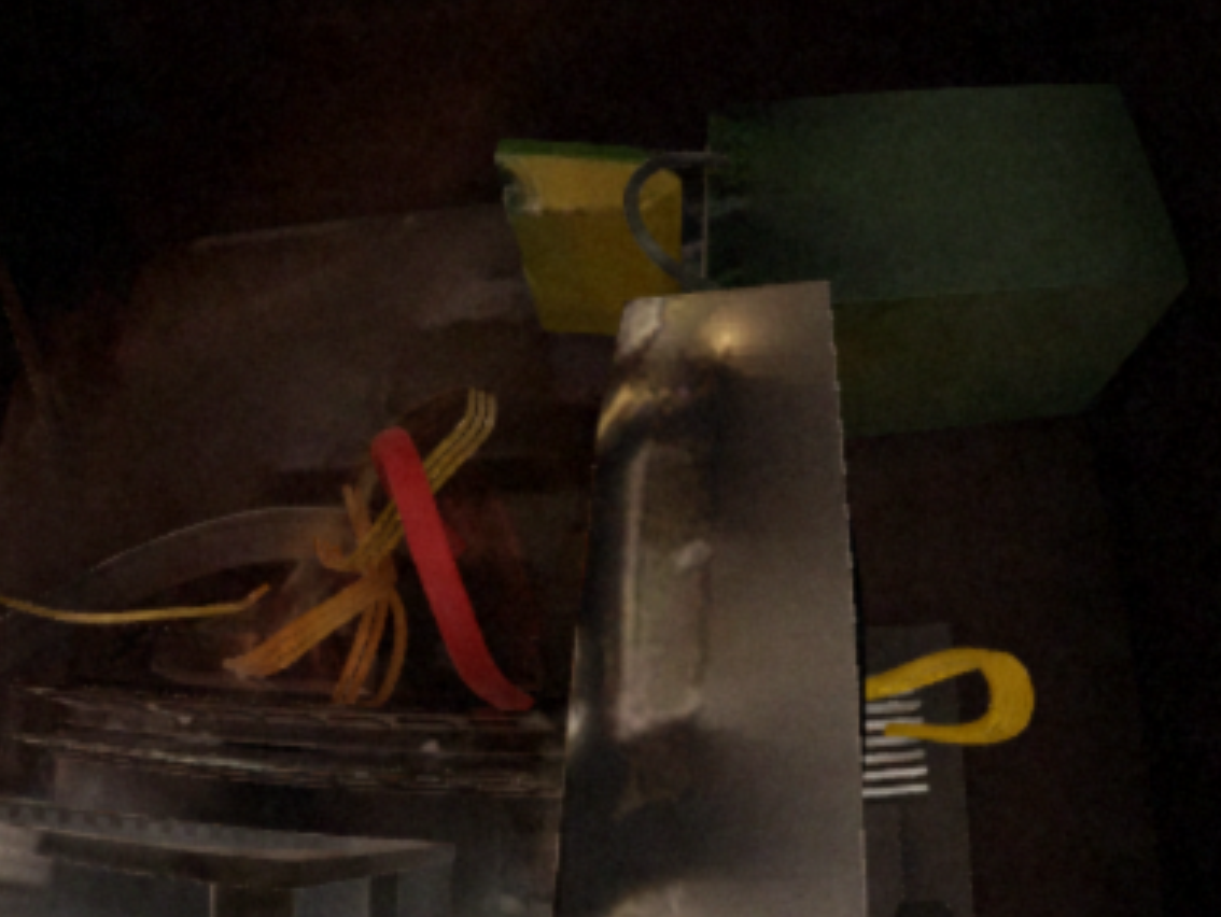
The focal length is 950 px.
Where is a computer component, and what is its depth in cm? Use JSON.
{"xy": [728, 537], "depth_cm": 12.4}
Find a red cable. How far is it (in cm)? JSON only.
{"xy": [469, 663], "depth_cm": 17.8}
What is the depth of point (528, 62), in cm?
23.9
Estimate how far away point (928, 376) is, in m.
0.23
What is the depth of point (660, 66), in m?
0.24
